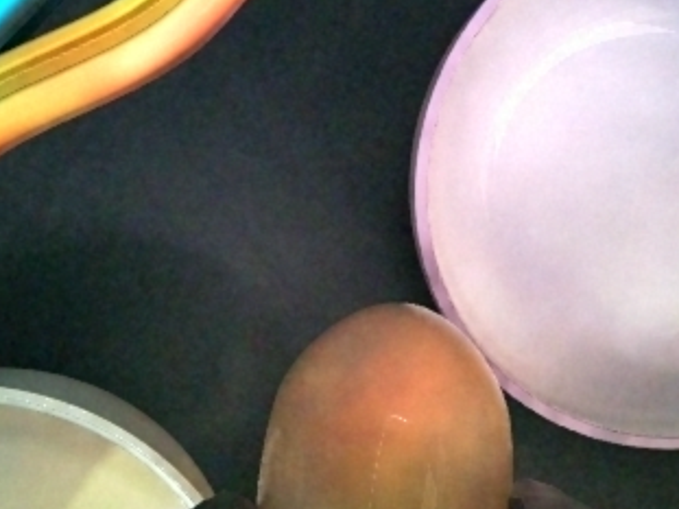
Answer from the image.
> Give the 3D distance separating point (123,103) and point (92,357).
5.9 cm
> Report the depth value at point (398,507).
18.8 cm
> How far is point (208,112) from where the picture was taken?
29.7 cm
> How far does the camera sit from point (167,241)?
29.9 cm
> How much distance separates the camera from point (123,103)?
29.5 cm
